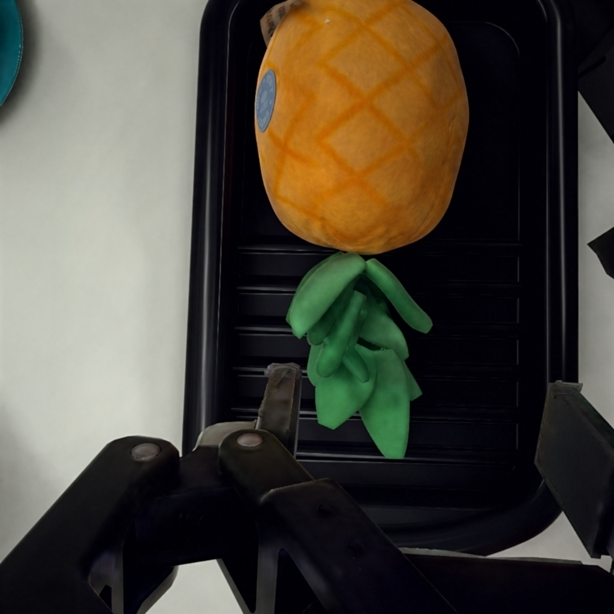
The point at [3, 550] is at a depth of 28 centimetres.
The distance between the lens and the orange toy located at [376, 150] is 21 centimetres.
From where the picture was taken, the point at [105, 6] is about 30 centimetres away.
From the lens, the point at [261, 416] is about 13 centimetres away.
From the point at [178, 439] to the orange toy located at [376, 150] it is 15 centimetres.
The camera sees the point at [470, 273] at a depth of 28 centimetres.
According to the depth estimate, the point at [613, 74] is 106 centimetres from the camera.
